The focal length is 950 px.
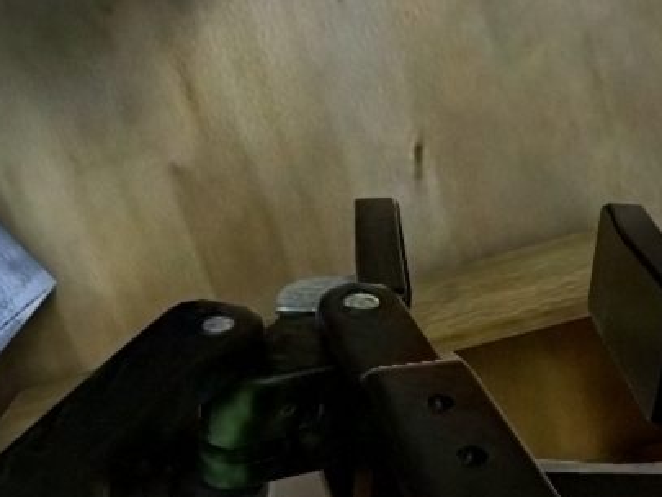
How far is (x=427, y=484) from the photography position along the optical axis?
84mm

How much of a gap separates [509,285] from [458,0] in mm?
102

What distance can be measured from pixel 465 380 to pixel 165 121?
0.907ft

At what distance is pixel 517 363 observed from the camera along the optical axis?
0.37m

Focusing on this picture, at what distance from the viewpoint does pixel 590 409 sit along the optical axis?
37.8 centimetres

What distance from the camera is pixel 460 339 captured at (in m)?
0.32

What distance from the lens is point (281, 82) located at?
1.140ft

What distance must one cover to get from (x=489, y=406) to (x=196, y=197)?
285 millimetres

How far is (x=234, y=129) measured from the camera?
357 millimetres

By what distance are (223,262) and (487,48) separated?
133 millimetres

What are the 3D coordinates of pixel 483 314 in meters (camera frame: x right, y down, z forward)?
(0.052, 0.023, 0.326)

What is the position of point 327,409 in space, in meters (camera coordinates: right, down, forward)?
(0.000, 0.021, 0.123)

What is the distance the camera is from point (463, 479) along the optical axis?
0.277ft

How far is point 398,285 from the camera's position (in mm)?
133

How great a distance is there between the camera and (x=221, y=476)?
121mm

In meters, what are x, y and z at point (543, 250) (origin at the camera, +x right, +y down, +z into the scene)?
(0.080, 0.001, 0.354)
